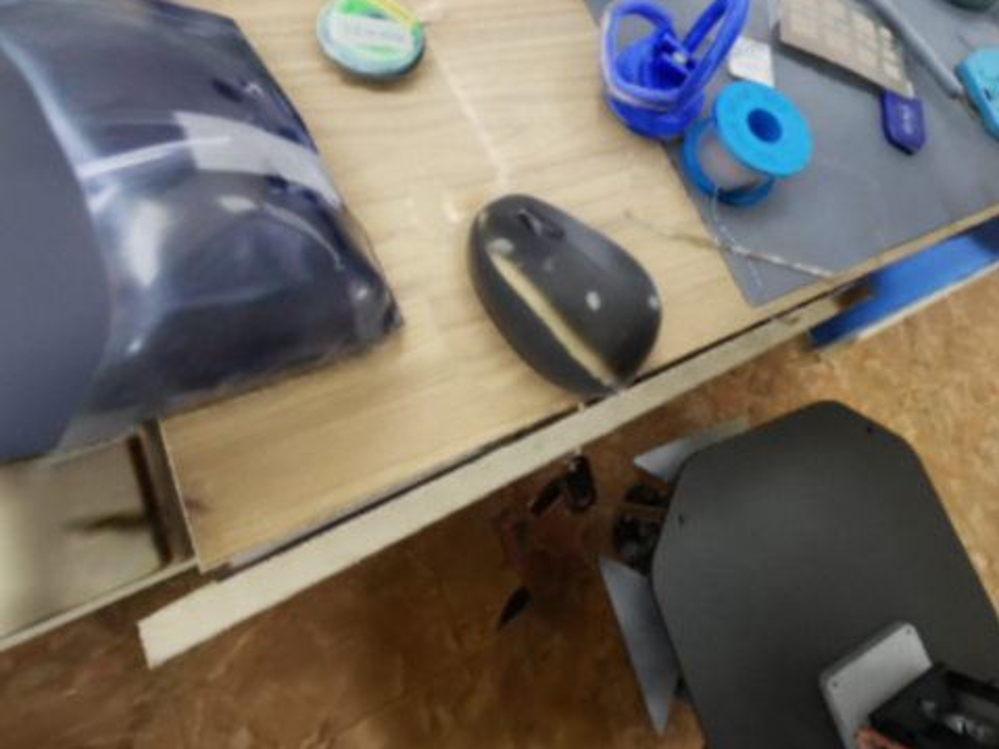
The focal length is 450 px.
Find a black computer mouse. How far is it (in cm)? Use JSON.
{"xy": [593, 336], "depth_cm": 16.6}
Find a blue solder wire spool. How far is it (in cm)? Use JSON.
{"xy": [768, 149], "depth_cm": 22.0}
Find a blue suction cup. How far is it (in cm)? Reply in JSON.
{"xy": [655, 65], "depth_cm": 22.1}
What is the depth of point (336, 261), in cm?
15.3
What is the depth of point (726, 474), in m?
0.639
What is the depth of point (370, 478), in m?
0.165
